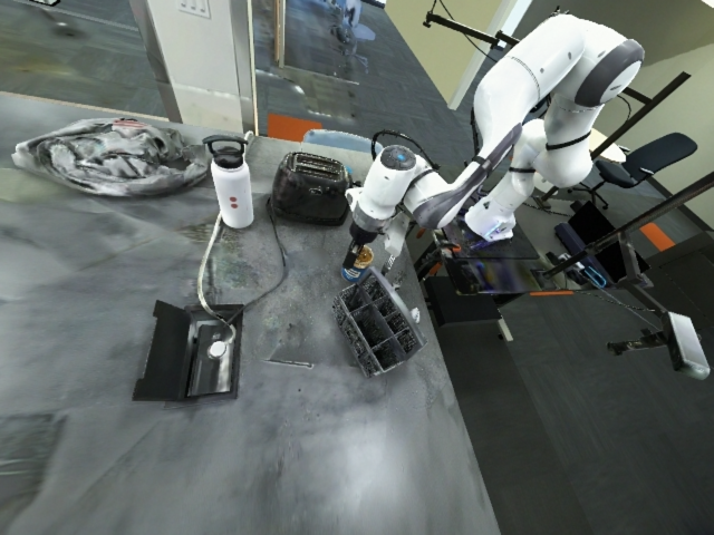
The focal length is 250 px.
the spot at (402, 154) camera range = 47.6 cm.
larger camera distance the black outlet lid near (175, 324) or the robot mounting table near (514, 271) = The robot mounting table.
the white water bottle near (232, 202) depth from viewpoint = 70.1 cm.
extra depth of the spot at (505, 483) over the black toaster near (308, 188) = 71.8 cm.
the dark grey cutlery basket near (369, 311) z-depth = 67.3 cm.
